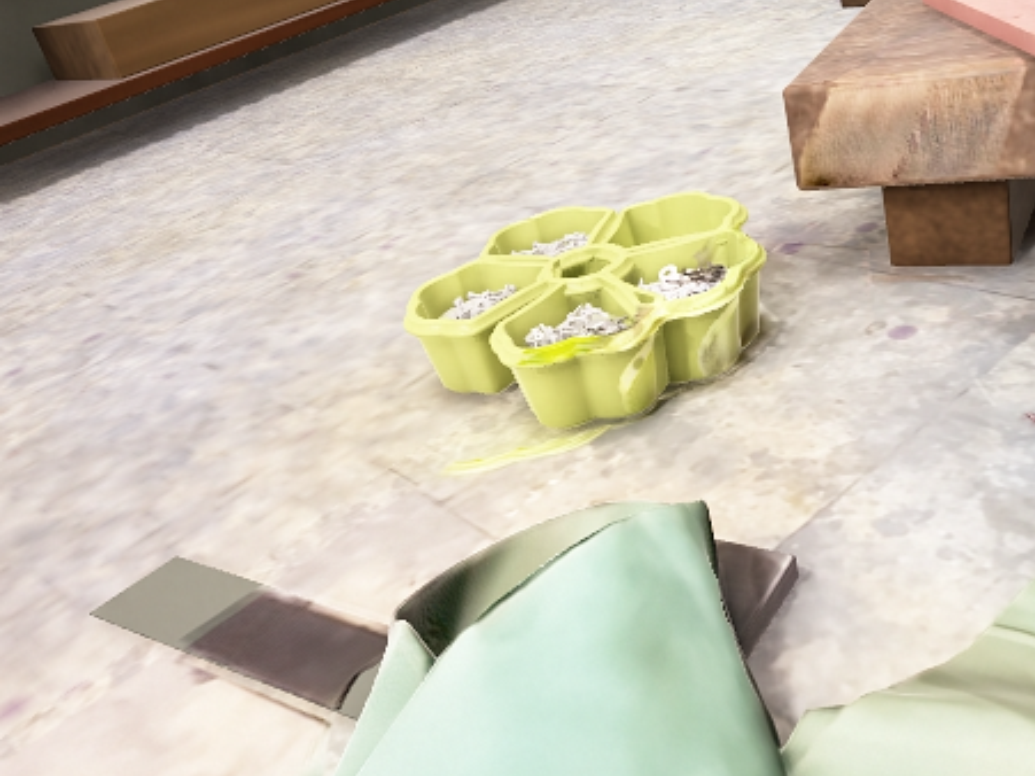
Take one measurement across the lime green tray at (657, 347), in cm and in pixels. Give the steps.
True size ≈ 20.6 cm
Edges: (422, 345), (759, 280)
Apparent size = √((759 − 422)² + (345 − 280)²) = 343 px
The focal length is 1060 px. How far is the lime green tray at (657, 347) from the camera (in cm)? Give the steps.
Distance = focal length × true size / apparent size = 1060 × 20.6 / 343 = 63.7 cm
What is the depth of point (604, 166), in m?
1.01
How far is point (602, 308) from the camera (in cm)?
64.4
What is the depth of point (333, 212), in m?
1.09
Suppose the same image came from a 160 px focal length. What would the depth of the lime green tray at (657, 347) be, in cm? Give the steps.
Distance = focal length × true size / apparent size = 160 × 20.6 / 343 = 9.6 cm
